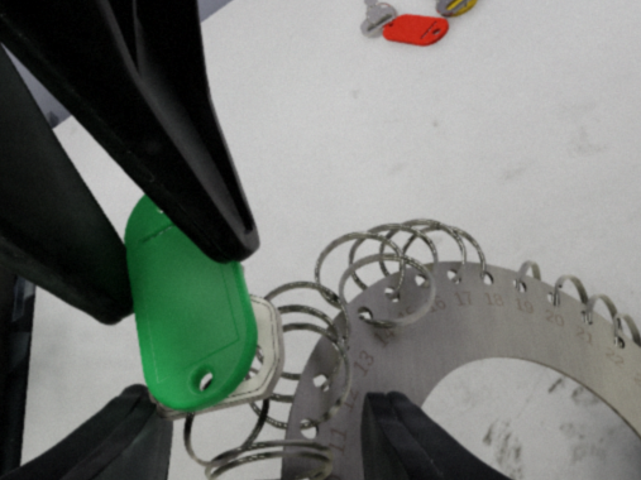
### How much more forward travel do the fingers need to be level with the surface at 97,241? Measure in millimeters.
17 mm

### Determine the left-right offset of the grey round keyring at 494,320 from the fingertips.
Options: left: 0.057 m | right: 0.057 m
right: 0.057 m

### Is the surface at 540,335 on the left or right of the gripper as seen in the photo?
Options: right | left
right

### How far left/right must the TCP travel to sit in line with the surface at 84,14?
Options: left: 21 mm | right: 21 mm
left: 21 mm

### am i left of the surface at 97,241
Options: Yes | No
No

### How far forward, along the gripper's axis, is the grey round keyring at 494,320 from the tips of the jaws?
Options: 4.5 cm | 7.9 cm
4.5 cm

